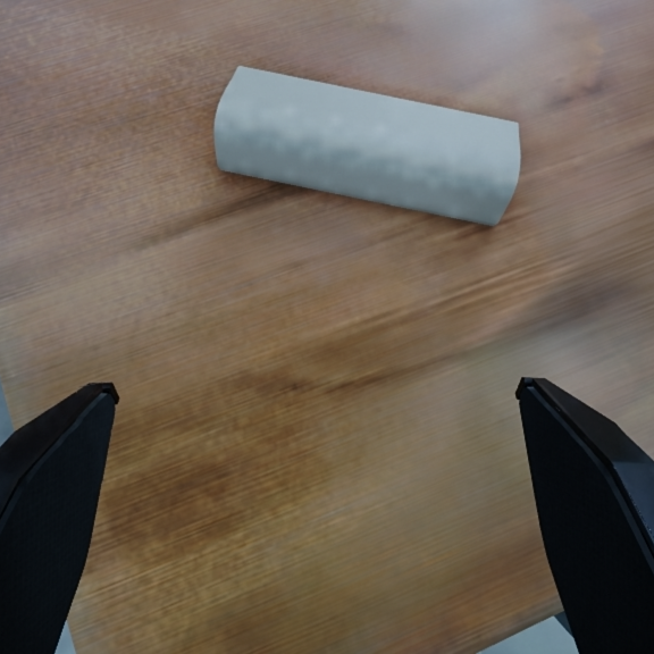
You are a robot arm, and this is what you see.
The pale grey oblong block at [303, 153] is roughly 0.060 m across.
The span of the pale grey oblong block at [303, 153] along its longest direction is 0.166 m.
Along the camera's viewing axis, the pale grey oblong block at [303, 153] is 0.265 m out.
